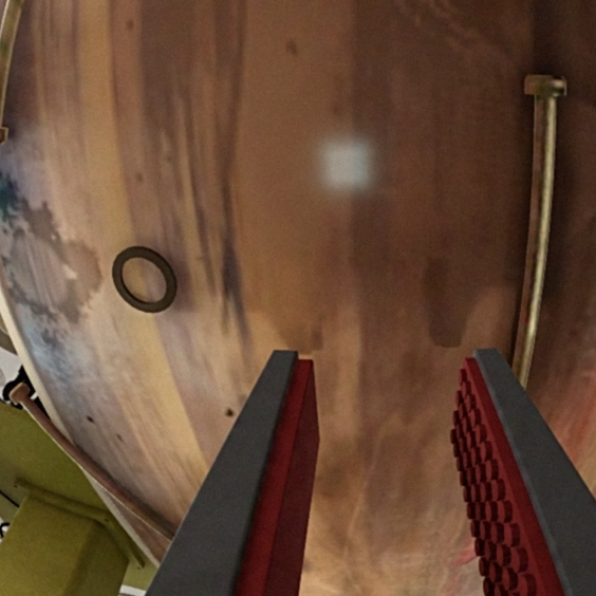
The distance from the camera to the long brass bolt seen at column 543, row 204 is 7.6 cm.
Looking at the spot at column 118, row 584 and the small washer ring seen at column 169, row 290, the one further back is the spot at column 118, row 584.
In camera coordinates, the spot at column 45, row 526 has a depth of 47.3 cm.
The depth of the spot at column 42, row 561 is 42.6 cm.
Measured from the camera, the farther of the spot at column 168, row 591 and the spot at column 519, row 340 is the spot at column 519, row 340.
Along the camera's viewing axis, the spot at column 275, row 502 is 4.9 cm out.
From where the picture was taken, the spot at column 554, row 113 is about 6.6 cm away.
